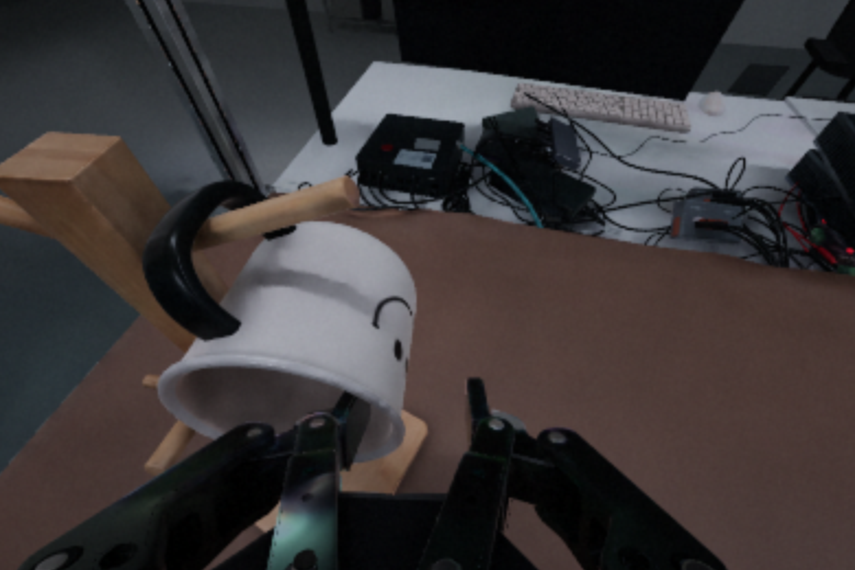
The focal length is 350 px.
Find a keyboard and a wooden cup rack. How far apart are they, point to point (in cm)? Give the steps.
Keyboard: at (628, 108), depth ≈ 88.5 cm
Wooden cup rack: at (49, 194), depth ≈ 10.3 cm
Difference in the image plane ≈ 73.8 cm
Depth difference = 88.5 - 10.3 = 78.2 cm
Straight-line distance = sqrt(difference in the image plane^2 + depth difference^2) = sqrt(73.8^2 + 78.2^2) = 107.5 cm
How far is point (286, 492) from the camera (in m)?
0.08
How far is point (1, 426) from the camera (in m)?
1.12
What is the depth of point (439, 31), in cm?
65.0
